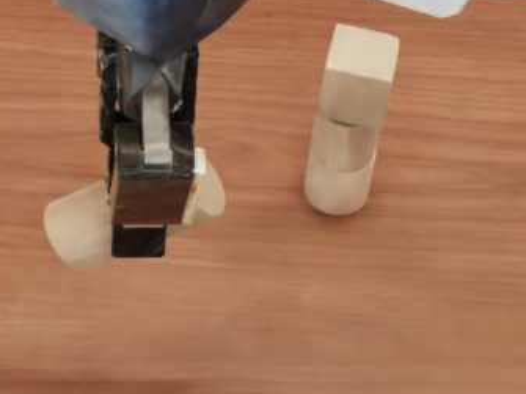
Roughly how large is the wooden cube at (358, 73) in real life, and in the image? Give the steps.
True span: about 4.1 cm
Opposite edges: (348, 123), (368, 30)
Apparent span = sqrt((368 - 348)^2 + (123 - 30)^2) = 95 px
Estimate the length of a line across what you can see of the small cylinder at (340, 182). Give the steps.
True span: about 2.9 cm
Opposite edges: (305, 182), (370, 182)
Apparent span = 370 - 305 = 65 px
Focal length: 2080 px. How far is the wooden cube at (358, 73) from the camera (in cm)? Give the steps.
Distance = focal length * true span / apparent span = 2080 * 4.1 / 95 = 89.8 cm
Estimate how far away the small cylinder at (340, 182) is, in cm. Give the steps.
Distance = focal length * true span / apparent span = 2080 * 2.9 / 65 = 92.8 cm
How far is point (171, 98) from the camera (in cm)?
72.9
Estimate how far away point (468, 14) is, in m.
1.025
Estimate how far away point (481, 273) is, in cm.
91.5
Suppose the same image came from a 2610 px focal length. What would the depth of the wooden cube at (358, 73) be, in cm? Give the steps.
Distance = focal length * true span / apparent span = 2610 * 4.1 / 95 = 112.6 cm
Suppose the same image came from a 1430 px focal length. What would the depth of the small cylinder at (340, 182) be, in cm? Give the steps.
Distance = focal length * true span / apparent span = 1430 * 2.9 / 65 = 63.8 cm
